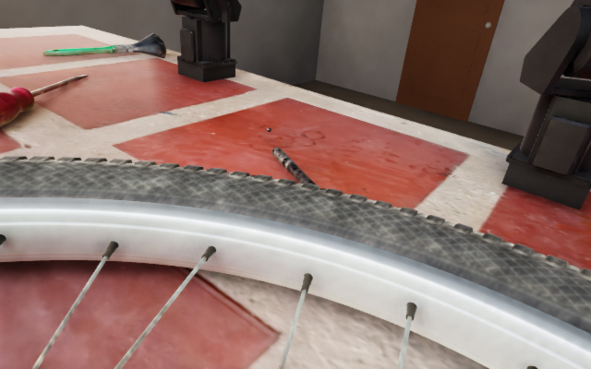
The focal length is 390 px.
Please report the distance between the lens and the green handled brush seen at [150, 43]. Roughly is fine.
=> 65cm
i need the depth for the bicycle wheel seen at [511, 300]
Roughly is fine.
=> 15cm
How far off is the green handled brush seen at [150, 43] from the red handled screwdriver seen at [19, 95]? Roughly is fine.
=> 30cm
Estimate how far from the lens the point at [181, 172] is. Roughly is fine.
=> 20cm
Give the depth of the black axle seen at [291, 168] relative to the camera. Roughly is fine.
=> 31cm
